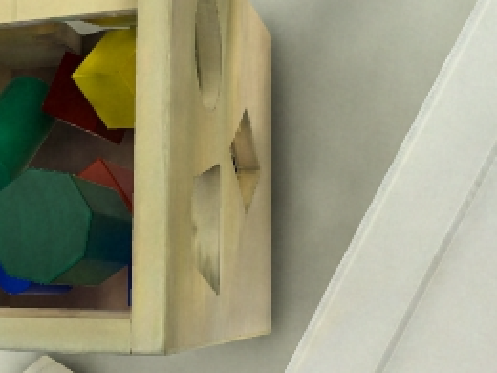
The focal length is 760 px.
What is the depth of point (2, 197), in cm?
26.0
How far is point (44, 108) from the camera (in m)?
0.339
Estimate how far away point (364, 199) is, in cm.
33.5
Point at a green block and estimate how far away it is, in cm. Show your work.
Position in the image: (83, 236)
Opposite edges: (53, 284), (69, 174)
Size in pixels = sqrt((69 - 53)^2 + (284 - 174)^2) = 111 px
True size: about 3.7 cm
Distance from the camera = focal length * true size / size in pixels = 760 * 3.7 / 111 = 25.3 cm
